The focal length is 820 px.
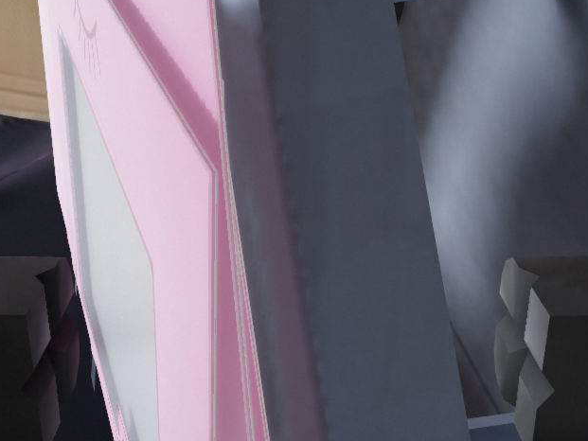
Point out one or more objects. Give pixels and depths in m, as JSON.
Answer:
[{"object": "pink window box", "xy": [120, 236], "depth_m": 0.195}]

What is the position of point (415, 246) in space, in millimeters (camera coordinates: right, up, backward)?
(28, -6, -187)

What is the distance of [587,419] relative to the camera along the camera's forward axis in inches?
3.40

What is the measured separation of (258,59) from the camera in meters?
0.185

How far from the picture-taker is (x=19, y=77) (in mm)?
579

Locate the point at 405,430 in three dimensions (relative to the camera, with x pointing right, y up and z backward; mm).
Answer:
(25, -46, -181)

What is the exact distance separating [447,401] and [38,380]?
117mm

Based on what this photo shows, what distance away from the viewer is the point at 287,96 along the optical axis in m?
0.181

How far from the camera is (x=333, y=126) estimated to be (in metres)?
0.184

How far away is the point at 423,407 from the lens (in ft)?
0.599

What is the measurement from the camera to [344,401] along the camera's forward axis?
177 mm

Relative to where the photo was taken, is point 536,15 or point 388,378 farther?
point 536,15

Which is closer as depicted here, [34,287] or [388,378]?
[34,287]

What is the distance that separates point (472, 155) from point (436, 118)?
5.8cm

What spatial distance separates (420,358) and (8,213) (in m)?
0.439

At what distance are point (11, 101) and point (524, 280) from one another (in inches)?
22.07

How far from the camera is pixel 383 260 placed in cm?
18.4
